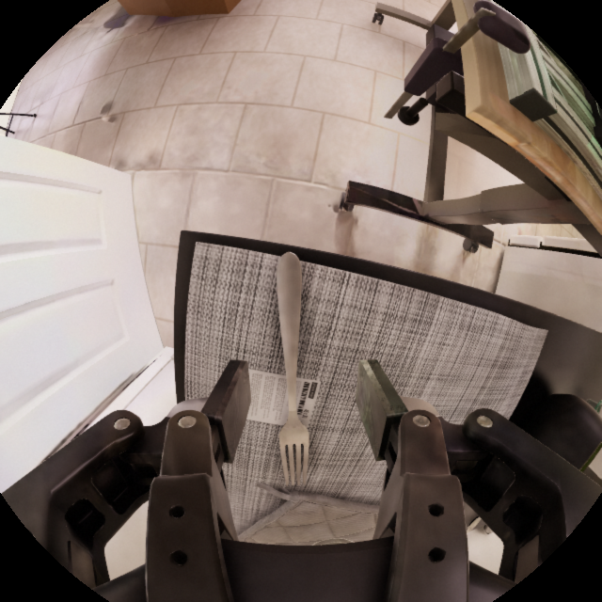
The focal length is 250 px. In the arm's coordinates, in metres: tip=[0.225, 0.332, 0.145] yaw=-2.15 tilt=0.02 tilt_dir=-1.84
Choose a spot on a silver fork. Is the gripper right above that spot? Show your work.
Silver fork: at (290, 437)
Going straight down, the gripper lands at: (300, 335)
Gap right in the image ≈ -0.009 m
Gap up in the image ≈ -0.086 m
Image right, in the arm's axes = (cos(yaw), sin(yaw)) = (cos(-2.15), sin(-2.15)) = (-0.547, -0.837)
Image up, in the arm's axes = (-sin(yaw), cos(yaw)) = (0.837, -0.547)
Move = gap right × image right + gap up × image up = -0.009 × (-0.547, -0.837) + (-0.086) × (0.837, -0.547) = (-0.067, 0.055) m
New position = tip + move = (0.225, 0.332) + (-0.067, 0.055) = (0.158, 0.387) m
Distance to move = √((-0.067)² + 0.055²) = 0.087 m
Lined up (within 0.02 m)? 0.087 ≥ 0.02, so no
